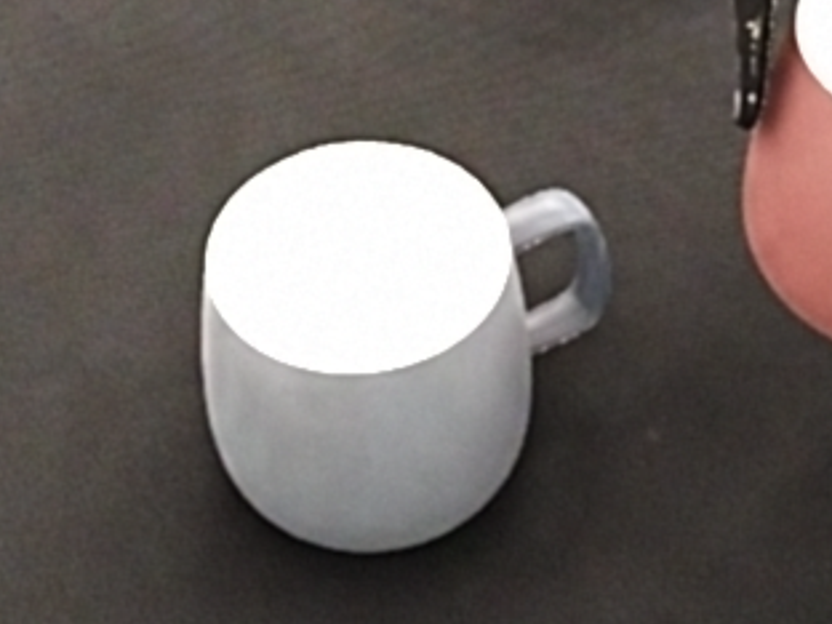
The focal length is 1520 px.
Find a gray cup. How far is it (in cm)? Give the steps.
Position in the image: (409, 422)
Edges: (333, 548), (439, 160)
Apparent span = √((439 - 333)² + (548 - 160)²) = 402 px
Physical span ≈ 11.0 cm
Distance = focal length × physical span / apparent span = 1520 × 11.0 / 402 = 41.6 cm
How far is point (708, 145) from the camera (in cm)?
54.9
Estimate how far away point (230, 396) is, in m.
0.398
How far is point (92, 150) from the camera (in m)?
0.554
